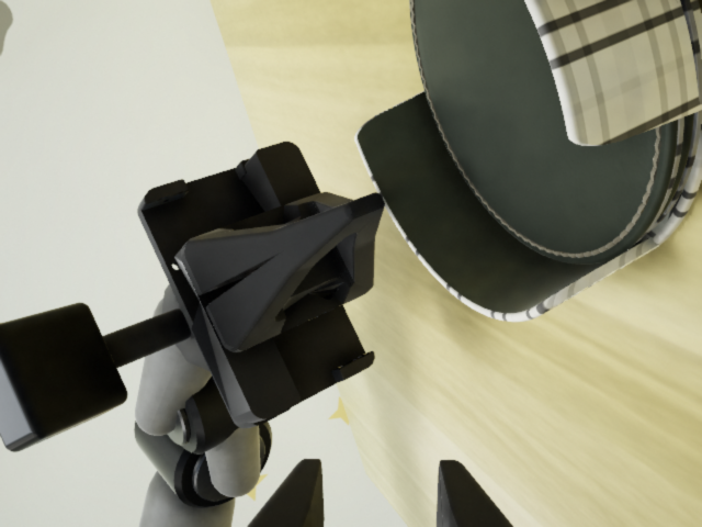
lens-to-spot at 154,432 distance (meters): 0.37
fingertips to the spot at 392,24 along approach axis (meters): 0.19
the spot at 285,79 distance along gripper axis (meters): 0.33
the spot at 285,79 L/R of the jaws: left
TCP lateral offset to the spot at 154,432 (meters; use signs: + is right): -0.11
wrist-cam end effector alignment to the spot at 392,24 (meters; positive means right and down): [+0.00, -0.04]
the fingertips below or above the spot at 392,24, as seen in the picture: below
